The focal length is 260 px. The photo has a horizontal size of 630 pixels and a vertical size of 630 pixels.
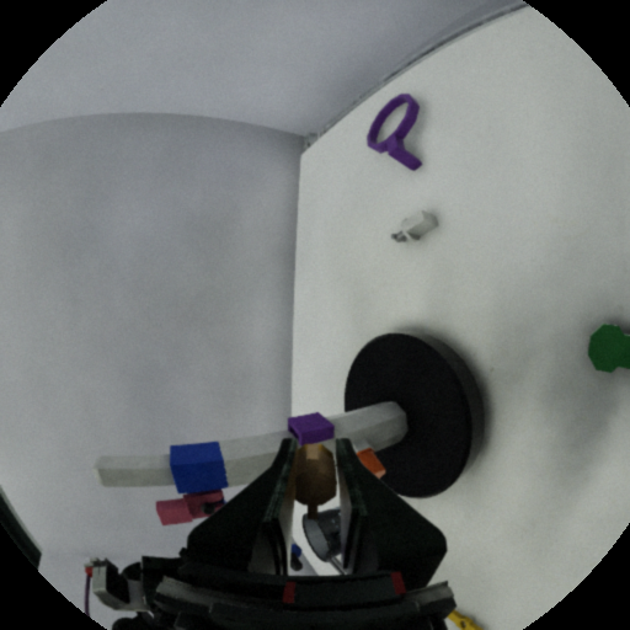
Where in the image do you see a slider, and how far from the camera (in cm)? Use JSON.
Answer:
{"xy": [193, 471], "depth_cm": 14.7}

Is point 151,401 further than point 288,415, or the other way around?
point 288,415

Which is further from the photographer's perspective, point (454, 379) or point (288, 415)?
point (288, 415)

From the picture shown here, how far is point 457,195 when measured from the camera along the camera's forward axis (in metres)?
0.211

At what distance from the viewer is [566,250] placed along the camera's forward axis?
12.5cm

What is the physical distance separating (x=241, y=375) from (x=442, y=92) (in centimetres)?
60.8

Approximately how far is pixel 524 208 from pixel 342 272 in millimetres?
276

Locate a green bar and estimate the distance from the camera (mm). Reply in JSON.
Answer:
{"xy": [607, 341], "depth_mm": 85}

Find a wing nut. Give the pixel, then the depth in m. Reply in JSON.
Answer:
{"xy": [320, 473], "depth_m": 0.099}

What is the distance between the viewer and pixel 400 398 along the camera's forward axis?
0.800ft

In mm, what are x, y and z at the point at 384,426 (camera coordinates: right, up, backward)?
(65, -103, -220)

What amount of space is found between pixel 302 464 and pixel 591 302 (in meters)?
0.217

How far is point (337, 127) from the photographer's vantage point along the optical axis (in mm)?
388

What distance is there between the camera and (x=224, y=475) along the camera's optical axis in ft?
0.519

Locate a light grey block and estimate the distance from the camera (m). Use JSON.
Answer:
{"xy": [421, 225], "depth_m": 0.233}

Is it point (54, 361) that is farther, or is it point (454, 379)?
point (54, 361)

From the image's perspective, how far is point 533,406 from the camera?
5.85 inches

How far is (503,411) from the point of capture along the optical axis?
17.3 centimetres

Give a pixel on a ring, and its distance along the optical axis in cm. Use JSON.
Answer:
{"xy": [399, 148], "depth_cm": 22.6}

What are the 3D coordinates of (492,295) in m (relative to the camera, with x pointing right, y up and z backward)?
(0.154, 0.016, -0.188)

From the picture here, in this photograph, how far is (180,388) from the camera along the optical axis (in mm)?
484

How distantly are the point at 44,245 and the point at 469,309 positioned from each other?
0.711 m
